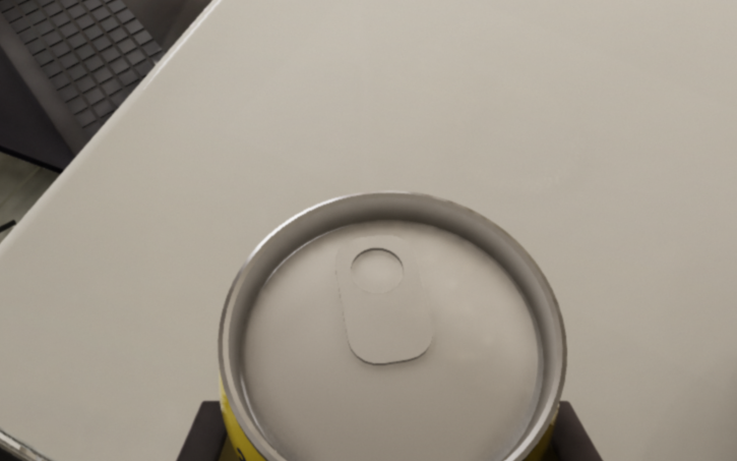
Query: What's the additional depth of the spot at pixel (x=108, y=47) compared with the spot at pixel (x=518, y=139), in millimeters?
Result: 425
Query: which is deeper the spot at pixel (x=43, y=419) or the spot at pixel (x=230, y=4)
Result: spot at pixel (x=230, y=4)
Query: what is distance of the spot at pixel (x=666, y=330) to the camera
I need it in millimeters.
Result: 283
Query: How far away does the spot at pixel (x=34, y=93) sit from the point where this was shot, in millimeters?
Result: 727
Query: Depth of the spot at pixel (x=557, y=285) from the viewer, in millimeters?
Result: 293
